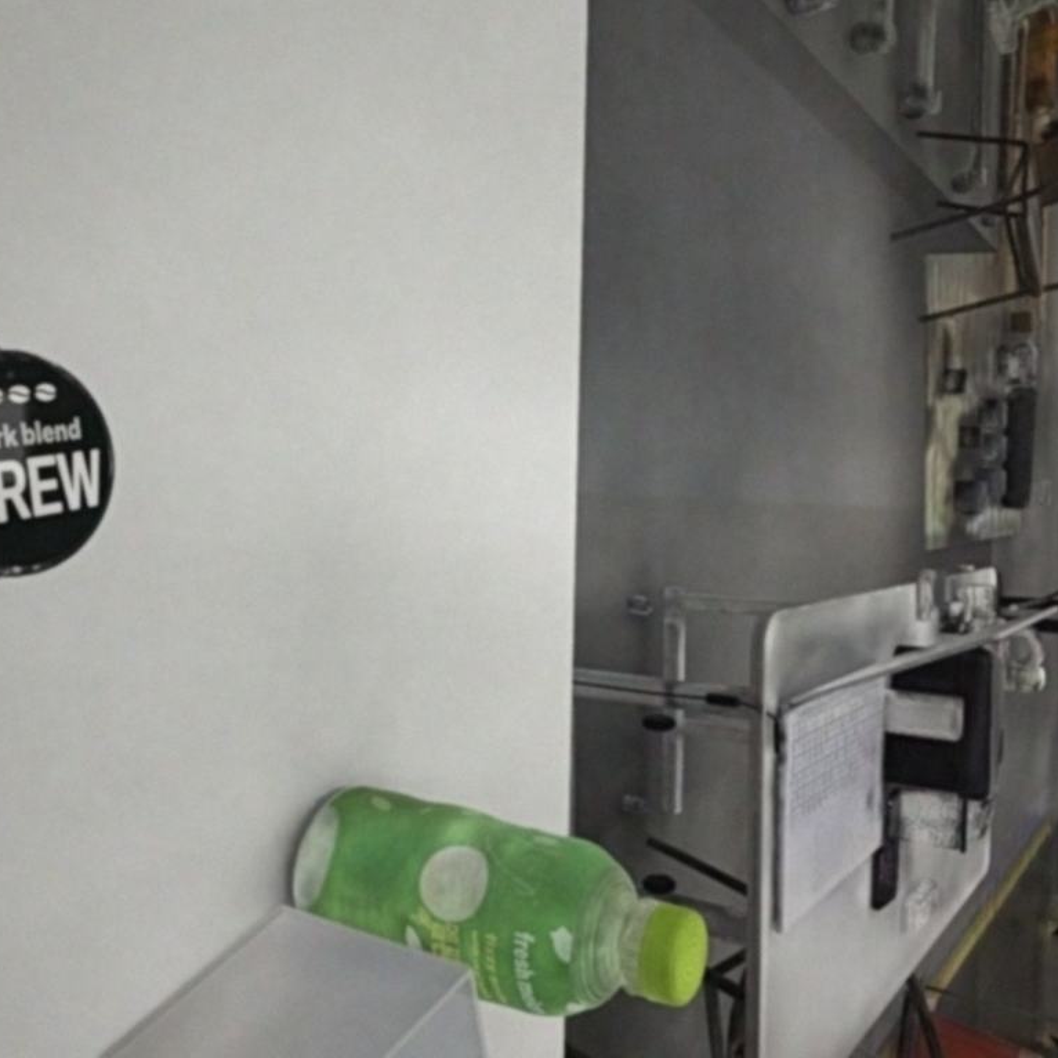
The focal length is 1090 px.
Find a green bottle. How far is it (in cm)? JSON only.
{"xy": [479, 883], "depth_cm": 37.1}
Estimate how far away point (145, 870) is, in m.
0.362
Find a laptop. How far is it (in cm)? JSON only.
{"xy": [836, 812], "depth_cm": 128.8}
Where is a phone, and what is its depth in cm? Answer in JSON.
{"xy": [880, 887], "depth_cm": 145.3}
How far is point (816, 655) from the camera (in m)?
1.256
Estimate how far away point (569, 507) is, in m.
0.586
